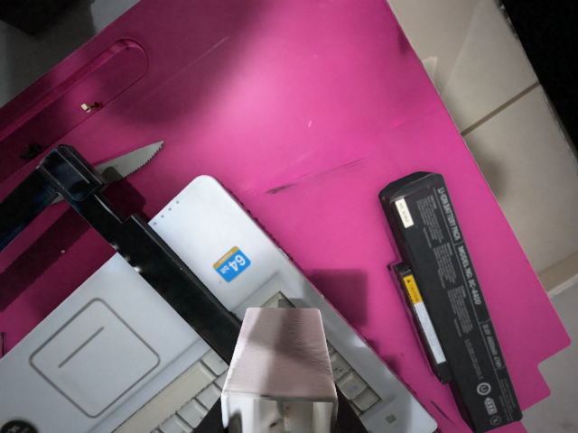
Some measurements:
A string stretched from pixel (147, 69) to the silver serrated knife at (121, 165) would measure 0.073 meters.
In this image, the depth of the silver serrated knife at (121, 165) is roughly 0.186 meters.
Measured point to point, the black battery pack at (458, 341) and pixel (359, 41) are 0.237 meters apart.
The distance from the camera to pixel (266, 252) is 0.164 meters.
